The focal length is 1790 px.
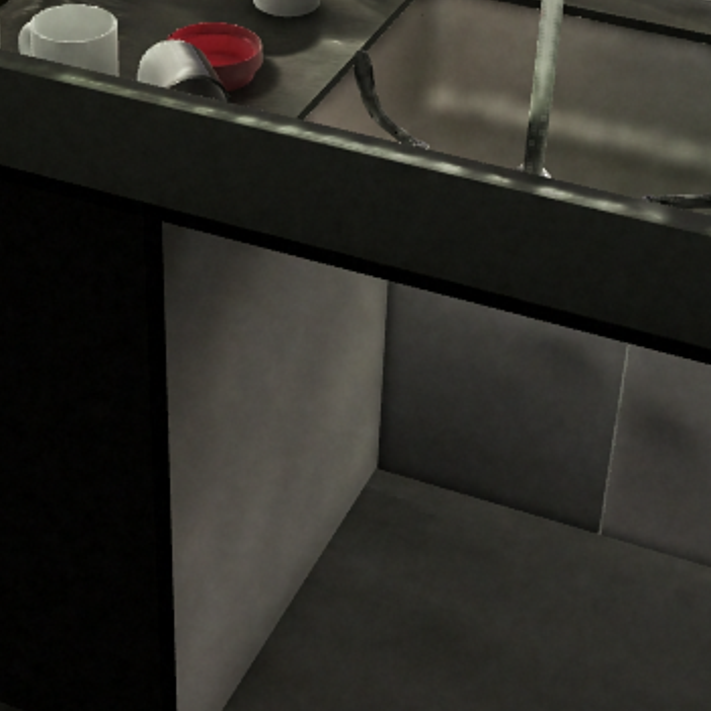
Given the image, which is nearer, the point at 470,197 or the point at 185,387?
the point at 470,197

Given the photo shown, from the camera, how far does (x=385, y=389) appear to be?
2.364m

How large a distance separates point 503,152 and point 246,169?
515 millimetres

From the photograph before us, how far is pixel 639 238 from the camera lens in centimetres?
137.4

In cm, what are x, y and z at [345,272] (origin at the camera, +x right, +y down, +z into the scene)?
(-1.2, -9.7, 208.4)

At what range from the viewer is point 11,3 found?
1851 millimetres

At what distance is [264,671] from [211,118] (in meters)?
0.870

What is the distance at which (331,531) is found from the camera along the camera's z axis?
2.309 meters

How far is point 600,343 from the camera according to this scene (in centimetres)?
218.8

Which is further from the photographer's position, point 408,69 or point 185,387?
point 408,69

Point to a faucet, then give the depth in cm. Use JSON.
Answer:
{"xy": [545, 47], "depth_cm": 141.1}

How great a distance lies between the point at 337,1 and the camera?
1883 millimetres

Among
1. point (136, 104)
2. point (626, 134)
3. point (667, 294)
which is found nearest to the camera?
point (667, 294)

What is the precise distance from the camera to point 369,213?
1.461m

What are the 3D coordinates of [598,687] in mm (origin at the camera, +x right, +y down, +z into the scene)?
(287, 393, 2127)

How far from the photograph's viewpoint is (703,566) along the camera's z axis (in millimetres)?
2302

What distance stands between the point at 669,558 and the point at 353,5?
0.867 metres

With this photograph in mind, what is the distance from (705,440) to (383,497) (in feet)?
1.444
